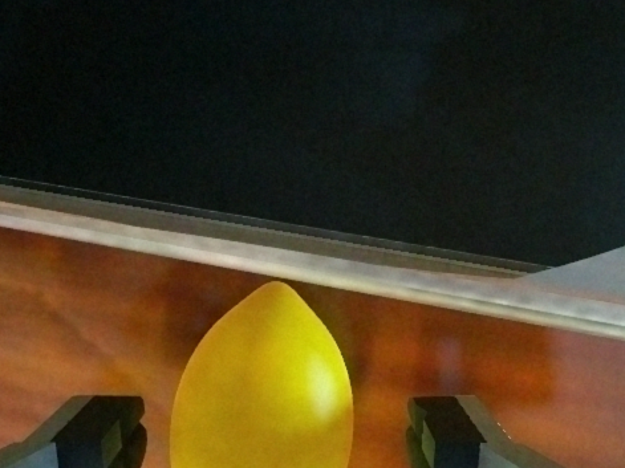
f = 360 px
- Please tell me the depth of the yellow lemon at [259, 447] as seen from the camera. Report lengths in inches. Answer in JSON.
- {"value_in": 2.5}
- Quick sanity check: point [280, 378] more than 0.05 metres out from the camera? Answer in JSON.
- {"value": true}
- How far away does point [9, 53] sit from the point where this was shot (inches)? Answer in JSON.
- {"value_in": 2.4}
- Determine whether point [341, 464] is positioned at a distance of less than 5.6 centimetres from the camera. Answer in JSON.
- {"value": false}
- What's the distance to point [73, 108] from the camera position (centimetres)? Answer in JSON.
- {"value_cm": 6.0}
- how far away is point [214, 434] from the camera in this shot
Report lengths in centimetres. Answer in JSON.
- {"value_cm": 6.4}
